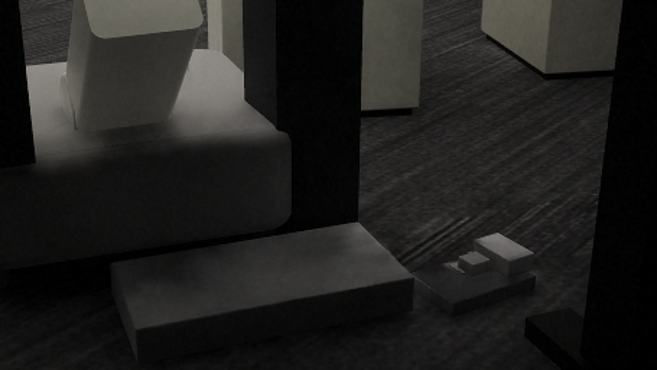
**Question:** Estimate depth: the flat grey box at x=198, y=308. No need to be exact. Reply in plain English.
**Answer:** The range from the camera to the flat grey box at x=198, y=308 is 4 feet.

